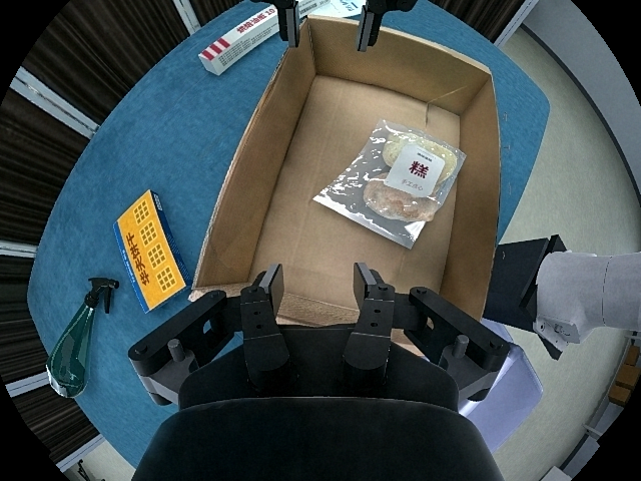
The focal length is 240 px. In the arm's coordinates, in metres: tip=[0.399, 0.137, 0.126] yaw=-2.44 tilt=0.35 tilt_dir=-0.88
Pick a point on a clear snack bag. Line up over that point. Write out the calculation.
Clear snack bag: at (408, 185)
Where the gripper would land: (318, 271)
Offset right in the image ≈ 0.110 m
Offset up in the image ≈ 0.101 m
Image right, in the arm's axes = (cos(yaw), sin(yaw)) = (cos(-2.44), sin(-2.44)) = (-0.764, -0.645)
Image up, in the arm's axes = (-sin(yaw), cos(yaw)) = (0.645, -0.764)
Move = offset right × image right + offset up × image up = 0.110 × (-0.764, -0.645) + 0.101 × (0.645, -0.764) = (-0.019, -0.148) m
Goal = tip + move = (0.399, 0.137) + (-0.019, -0.148) = (0.380, -0.011) m
Length of the move = √((-0.019)² + (-0.148)²) = 0.149 m
Lined up before moving (within 0.02 m)? 0.149 ≥ 0.02, so no
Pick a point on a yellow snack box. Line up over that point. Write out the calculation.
Yellow snack box: at (138, 224)
Where the gripper would land: (318, 271)
Offset right in the image ≈ -0.272 m
Offset up in the image ≈ 0.066 m
Image right, in the arm's axes = (cos(yaw), sin(yaw)) = (cos(-2.44), sin(-2.44)) = (-0.764, -0.645)
Image up, in the arm's axes = (-sin(yaw), cos(yaw)) = (0.645, -0.764)
Move = offset right × image right + offset up × image up = -0.272 × (-0.764, -0.645) + 0.066 × (0.645, -0.764) = (0.250, 0.125) m
Goal = tip + move = (0.399, 0.137) + (0.250, 0.125) = (0.649, 0.262) m
Length of the move = √(0.250² + 0.125²) = 0.280 m
Lined up before moving (within 0.02 m)? 0.280 ≥ 0.02, so no
